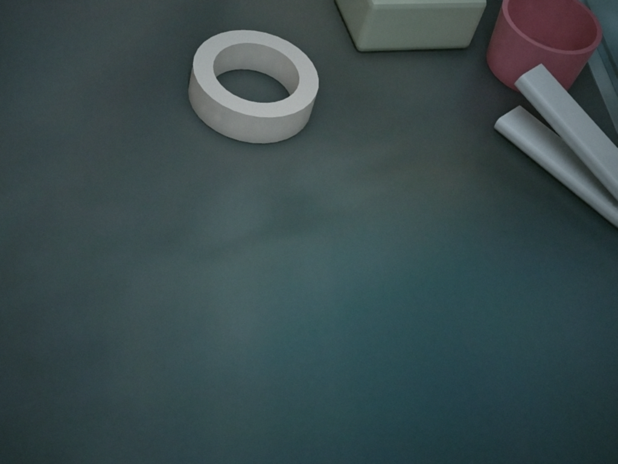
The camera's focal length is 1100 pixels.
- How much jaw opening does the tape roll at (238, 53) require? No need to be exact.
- 6cm
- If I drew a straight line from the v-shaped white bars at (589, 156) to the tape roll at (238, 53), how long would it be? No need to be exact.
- 19cm
